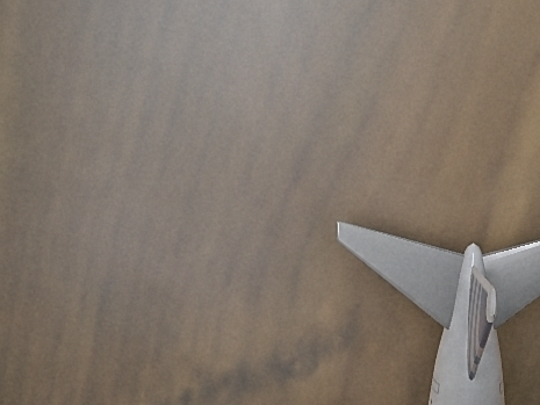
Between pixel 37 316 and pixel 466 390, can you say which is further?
pixel 37 316

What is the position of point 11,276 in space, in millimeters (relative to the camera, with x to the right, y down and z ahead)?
(-56, 16, 223)

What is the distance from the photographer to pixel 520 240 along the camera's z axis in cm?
20.9

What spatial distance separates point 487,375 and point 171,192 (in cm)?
7.6

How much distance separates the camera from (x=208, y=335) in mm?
222

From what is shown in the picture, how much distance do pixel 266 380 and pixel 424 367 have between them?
3.5 cm

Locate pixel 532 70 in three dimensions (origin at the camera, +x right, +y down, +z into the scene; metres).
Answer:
(0.053, -0.027, 0.201)

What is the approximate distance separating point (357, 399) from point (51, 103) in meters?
0.09

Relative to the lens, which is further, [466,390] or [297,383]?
[297,383]

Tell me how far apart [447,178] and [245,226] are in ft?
0.14

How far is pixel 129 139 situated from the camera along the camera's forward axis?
0.21 metres

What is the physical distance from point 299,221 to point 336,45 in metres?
0.04

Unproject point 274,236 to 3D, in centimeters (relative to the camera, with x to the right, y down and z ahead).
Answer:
(0.1, 0.7, 21.5)

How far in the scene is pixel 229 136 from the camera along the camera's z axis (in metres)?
0.21

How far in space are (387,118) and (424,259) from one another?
0.105 ft

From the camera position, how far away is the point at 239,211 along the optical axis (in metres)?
0.21

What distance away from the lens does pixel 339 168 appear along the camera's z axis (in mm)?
210

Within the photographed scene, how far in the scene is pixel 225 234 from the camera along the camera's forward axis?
21.6 cm

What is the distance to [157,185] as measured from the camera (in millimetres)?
214

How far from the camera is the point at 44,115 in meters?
0.21
